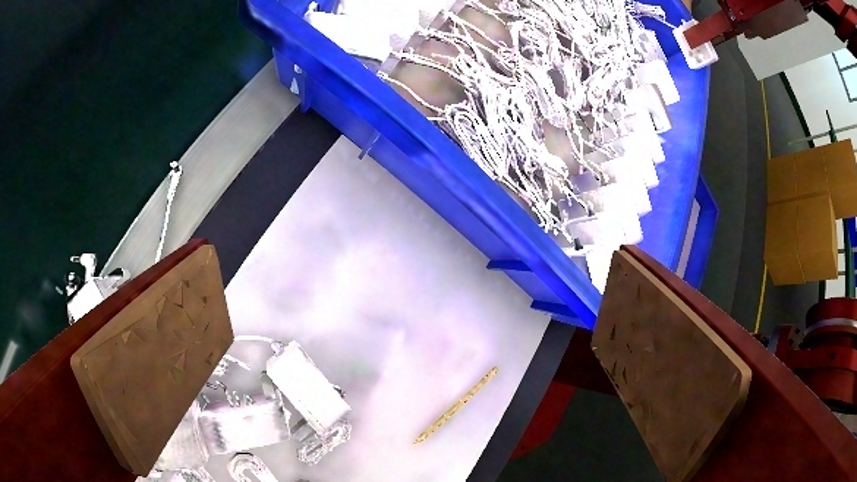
Query: To have my jaws aim straight at the adapter near (x=643, y=98), which way in my camera view: up or down?
Result: Up
Query: distance camera the spot at pixel (x=343, y=290)
Result: 26.1 cm
Query: up/down in my cam frame to face the spot at pixel (x=221, y=378)
Result: Down
Query: How far in front of the tool tip does the spot at pixel (x=221, y=378) sit along the gripper's pointing direction, ignoring sideways offset?
Result: 11.1 cm
Query: quick one: wrist camera frame, up or down for the fingers to point at the spot at pixel (x=292, y=340)
Result: Down
Query: How much lateral travel brings the tool tip in line with the adapter near (x=643, y=98)?
Result: Right: 23.3 cm
